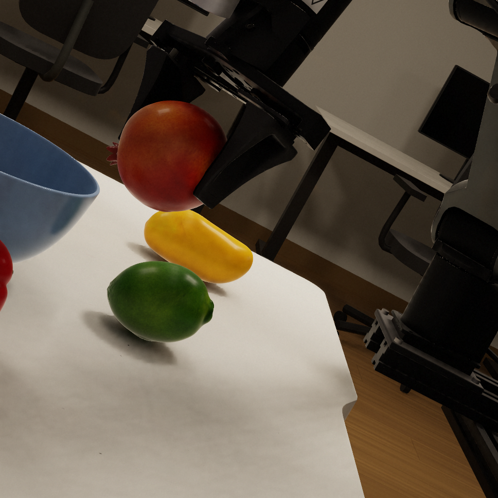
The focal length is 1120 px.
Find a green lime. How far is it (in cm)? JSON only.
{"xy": [146, 300], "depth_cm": 90.8}
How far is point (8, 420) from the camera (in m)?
0.681
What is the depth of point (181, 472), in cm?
73.8
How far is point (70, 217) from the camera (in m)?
0.859
